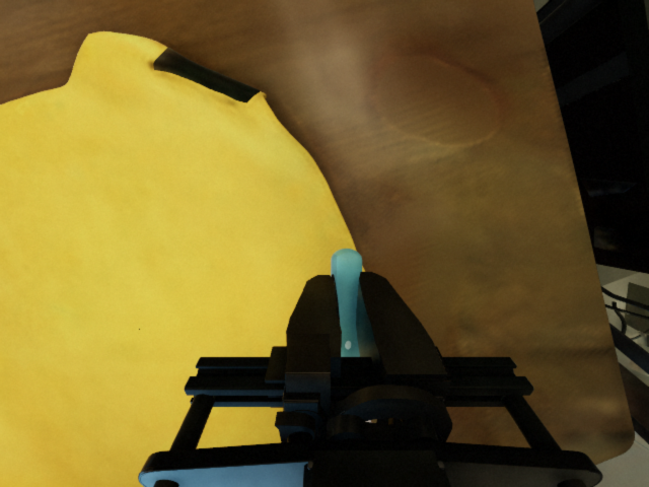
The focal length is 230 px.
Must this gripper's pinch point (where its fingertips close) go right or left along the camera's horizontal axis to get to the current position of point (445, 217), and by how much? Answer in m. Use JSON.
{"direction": "right", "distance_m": 0.070}

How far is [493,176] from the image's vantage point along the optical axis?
15.2 centimetres

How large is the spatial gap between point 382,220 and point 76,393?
221 millimetres

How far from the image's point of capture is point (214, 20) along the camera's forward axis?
0.442ft

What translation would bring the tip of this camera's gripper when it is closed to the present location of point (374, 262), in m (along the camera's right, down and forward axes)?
(0.023, -0.010, 0.043)

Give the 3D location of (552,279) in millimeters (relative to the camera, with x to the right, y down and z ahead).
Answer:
(160, 25, 161)

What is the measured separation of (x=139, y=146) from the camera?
0.442 feet

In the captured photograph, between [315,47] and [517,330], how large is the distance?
231mm

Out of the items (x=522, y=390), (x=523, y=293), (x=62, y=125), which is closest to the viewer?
(x=522, y=390)

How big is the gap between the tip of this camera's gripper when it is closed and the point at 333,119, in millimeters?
106

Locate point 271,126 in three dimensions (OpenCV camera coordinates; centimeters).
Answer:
(-3.0, -6.6, 12.8)

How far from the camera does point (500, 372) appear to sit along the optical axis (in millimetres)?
71

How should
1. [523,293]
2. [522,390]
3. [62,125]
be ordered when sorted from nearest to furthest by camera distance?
[522,390] < [62,125] < [523,293]

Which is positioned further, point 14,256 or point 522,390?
point 14,256

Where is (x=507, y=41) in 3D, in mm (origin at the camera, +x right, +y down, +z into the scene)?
(117, -130, 147)

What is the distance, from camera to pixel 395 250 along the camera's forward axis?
15.2 cm

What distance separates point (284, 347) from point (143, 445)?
160mm

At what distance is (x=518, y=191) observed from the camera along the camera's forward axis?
0.15 metres

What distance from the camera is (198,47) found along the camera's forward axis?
13.5 centimetres

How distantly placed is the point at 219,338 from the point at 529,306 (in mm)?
212

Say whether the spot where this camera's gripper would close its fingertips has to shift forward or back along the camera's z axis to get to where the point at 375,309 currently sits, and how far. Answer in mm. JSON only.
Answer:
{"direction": "back", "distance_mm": 30}

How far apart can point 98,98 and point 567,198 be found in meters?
0.30

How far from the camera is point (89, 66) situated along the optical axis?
124mm

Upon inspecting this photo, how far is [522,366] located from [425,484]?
17.8 cm

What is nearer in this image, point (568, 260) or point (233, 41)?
point (233, 41)

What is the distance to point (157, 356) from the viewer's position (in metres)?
0.14
